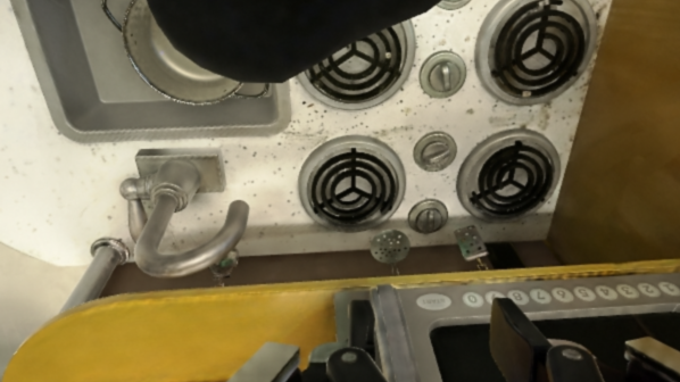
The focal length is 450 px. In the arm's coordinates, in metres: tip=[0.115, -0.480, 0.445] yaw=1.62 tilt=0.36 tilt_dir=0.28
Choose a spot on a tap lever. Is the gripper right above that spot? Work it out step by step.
Tap lever: pixel (127, 192)
Spot straight below the gripper: (350, 63)
Gap right in the image ≈ -0.240 m
Gap up in the image ≈ -0.123 m
Image right, in the arm's axes = (cos(yaw), sin(yaw)) = (cos(1.62), sin(1.62)) = (-0.049, 0.999)
Image up, in the arm's axes = (-sin(yaw), cos(yaw)) = (-0.999, -0.049)
Move = gap right * image right + gap up * image up = -0.240 * (-0.049, 0.999) + (-0.123) * (-0.999, -0.049) = (0.135, -0.234) m
Goal = tip + move = (0.115, -0.480) + (0.135, -0.234) = (0.250, -0.714) m
Distance to move = sqrt(0.135^2 + (-0.234)^2) = 0.270 m
Lined up (within 0.02 m)? 0.270 >= 0.02, so no
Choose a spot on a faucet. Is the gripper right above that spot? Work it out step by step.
Faucet: pixel (185, 176)
Spot straight below the gripper: (350, 63)
Gap right in the image ≈ -0.180 m
Gap up in the image ≈ -0.109 m
Image right, in the arm's axes = (cos(yaw), sin(yaw)) = (cos(1.62), sin(1.62)) = (-0.049, 0.999)
Image up, in the arm's axes = (-sin(yaw), cos(yaw)) = (-0.999, -0.049)
Move = gap right * image right + gap up * image up = -0.180 * (-0.049, 0.999) + (-0.109) * (-0.999, -0.049) = (0.118, -0.174) m
Goal = tip + move = (0.115, -0.480) + (0.118, -0.174) = (0.233, -0.654) m
Distance to move = sqrt(0.118^2 + (-0.174)^2) = 0.210 m
Lined up (within 0.02 m)? 0.210 >= 0.02, so no
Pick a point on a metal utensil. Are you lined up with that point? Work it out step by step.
Metal utensil: pixel (378, 243)
Spot straight below the gripper: (350, 63)
Gap right in the image ≈ 0.029 m
Gap up in the image ≈ -0.196 m
Image right, in the arm's axes = (cos(yaw), sin(yaw)) = (cos(1.62), sin(1.62)) = (-0.049, 0.999)
Image up, in the arm's axes = (-sin(yaw), cos(yaw)) = (-0.999, -0.049)
Move = gap right * image right + gap up * image up = 0.029 * (-0.049, 0.999) + (-0.196) * (-0.999, -0.049) = (0.194, 0.039) m
Goal = tip + move = (0.115, -0.480) + (0.194, 0.039) = (0.309, -0.441) m
Distance to move = sqrt(0.194^2 + 0.039^2) = 0.198 m
Lined up (within 0.02 m)? 0.198 >= 0.02, so no
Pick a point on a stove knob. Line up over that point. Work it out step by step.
Stove knob: pixel (447, 81)
Spot straight below the gripper: (350, 63)
Gap right in the image ≈ 0.104 m
Gap up in the image ≈ -0.016 m
Image right, in the arm's axes = (cos(yaw), sin(yaw)) = (cos(1.62), sin(1.62)) = (-0.049, 0.999)
Image up, in the arm's axes = (-sin(yaw), cos(yaw)) = (-0.999, -0.049)
Move = gap right * image right + gap up * image up = 0.104 * (-0.049, 0.999) + (-0.016) * (-0.999, -0.049) = (0.011, 0.105) m
Goal = tip + move = (0.115, -0.480) + (0.011, 0.105) = (0.126, -0.375) m
Distance to move = sqrt(0.011^2 + 0.105^2) = 0.106 m
Lined up already (within 0.02 m)? 0.106 >= 0.02, so no
